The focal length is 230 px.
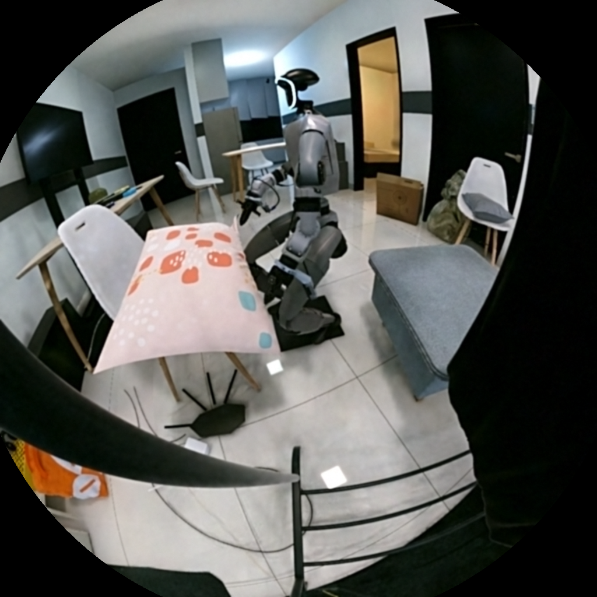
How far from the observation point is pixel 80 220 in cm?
44.6

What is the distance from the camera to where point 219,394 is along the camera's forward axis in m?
0.86

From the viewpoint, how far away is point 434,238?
170.8cm

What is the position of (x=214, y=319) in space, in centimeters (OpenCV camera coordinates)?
(-17.0, 4.3, 43.7)

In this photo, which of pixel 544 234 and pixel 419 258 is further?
pixel 419 258

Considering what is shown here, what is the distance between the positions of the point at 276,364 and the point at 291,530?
26.84 inches

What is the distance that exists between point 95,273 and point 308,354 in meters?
0.88

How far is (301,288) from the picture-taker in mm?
729

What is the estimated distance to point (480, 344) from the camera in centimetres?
26.0

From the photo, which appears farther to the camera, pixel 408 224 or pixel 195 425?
pixel 408 224

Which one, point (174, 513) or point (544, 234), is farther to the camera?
point (174, 513)

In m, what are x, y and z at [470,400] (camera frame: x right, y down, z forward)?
(0.316, 0.188, 0.301)

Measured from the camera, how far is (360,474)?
57.7cm

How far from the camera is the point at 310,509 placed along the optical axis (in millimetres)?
499

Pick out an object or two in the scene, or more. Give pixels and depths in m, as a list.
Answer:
- clothes rack (146, 457): 0.052 m
- pink pillow (192, 275): 0.475 m
- white chair (484, 176): 1.147 m
- desk (46, 254): 0.493 m
- carton (397, 206): 1.916 m

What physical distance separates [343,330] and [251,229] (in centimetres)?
147.5

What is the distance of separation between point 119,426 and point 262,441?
32.07 inches

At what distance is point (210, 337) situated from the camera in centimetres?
42.7
